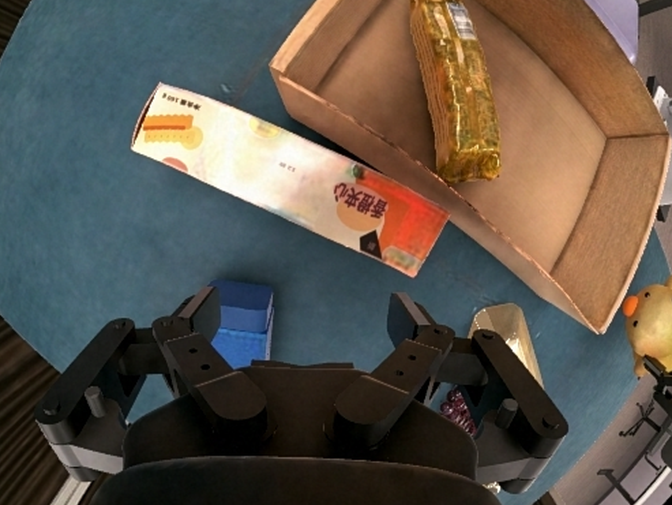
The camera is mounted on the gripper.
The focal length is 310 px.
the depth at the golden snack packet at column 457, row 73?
207 millimeters
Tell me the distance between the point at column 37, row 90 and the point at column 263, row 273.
377 millimeters
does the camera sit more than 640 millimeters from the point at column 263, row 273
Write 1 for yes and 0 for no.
0
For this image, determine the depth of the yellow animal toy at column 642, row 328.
225 millimeters
